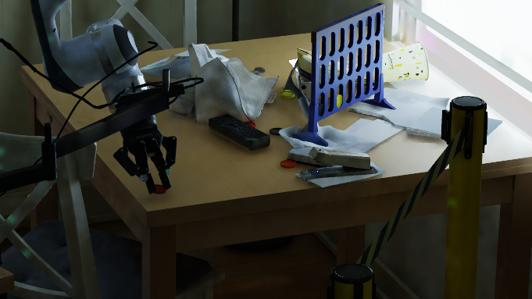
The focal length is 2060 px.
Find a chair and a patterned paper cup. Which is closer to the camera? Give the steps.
Chair: pixel (80, 241), depth ≈ 401.4 cm
Patterned paper cup: pixel (405, 69), depth ≈ 468.7 cm
Compare the depths: 401.4 < 468.7
Answer: chair
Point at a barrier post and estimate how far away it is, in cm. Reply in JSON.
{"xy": [360, 273], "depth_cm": 310.5}
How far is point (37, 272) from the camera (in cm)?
435.4
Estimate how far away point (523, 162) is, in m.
4.31
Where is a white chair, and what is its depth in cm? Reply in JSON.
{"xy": [126, 5], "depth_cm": 544.3}
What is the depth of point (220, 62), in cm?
445.8
